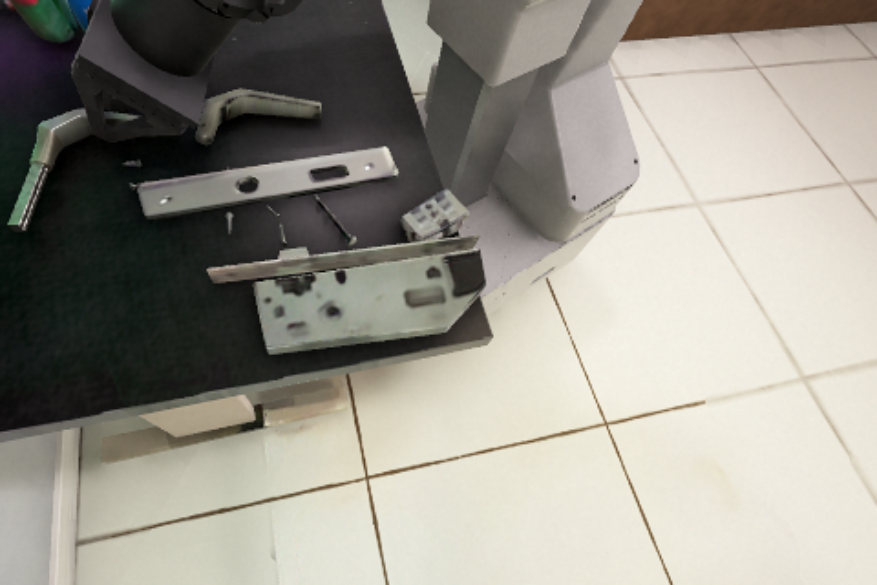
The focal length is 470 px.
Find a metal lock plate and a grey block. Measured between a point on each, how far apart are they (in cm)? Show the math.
Metal lock plate: pixel (300, 178), depth ≈ 35.0 cm
Grey block: pixel (439, 218), depth ≈ 33.7 cm
Offset across the image ≈ 10.7 cm
Depth offset = 35.0 - 33.7 = 1.3 cm
Straight-line distance = sqrt(offset across the image^2 + depth offset^2) = sqrt(10.7^2 + 1.3^2) = 10.8 cm
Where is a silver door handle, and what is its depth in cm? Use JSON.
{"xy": [42, 159], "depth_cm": 32.7}
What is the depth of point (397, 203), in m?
0.358
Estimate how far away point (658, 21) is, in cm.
167.5
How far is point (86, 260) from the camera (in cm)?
31.3
